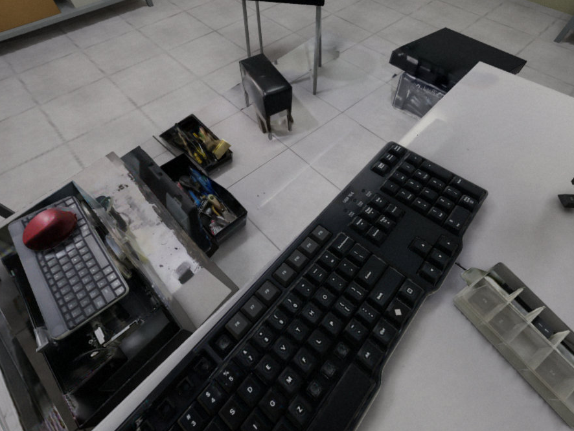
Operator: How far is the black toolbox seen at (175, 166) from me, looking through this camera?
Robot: The camera is 1205 mm from the black toolbox seen at (175, 166).
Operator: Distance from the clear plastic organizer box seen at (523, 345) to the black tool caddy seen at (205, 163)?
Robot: Best guess: 1250 mm.
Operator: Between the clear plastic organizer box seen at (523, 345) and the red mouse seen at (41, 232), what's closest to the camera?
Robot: The clear plastic organizer box.
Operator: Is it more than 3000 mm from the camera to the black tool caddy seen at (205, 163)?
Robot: nope
